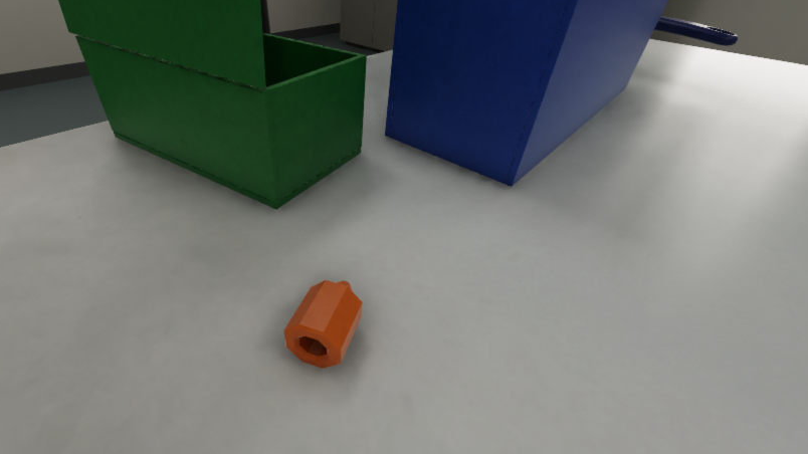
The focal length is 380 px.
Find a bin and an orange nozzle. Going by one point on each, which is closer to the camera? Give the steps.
Bin: pixel (170, 66), depth: about 20.9 cm
Orange nozzle: pixel (322, 327), depth: about 13.4 cm
Compare the depths: 13.4 < 20.9
Answer: orange nozzle
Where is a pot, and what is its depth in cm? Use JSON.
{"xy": [705, 36], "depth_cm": 44.6}
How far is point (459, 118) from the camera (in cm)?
26.4
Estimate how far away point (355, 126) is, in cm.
26.7
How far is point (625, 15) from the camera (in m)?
0.28
